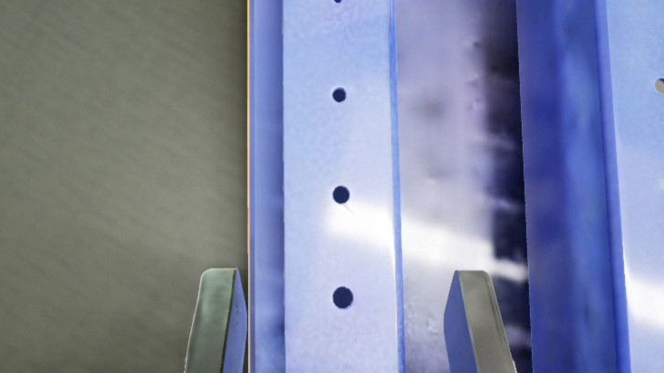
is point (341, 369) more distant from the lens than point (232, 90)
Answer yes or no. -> no
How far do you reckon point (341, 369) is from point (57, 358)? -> approx. 12.4 cm
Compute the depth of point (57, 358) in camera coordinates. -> approx. 20.0 cm
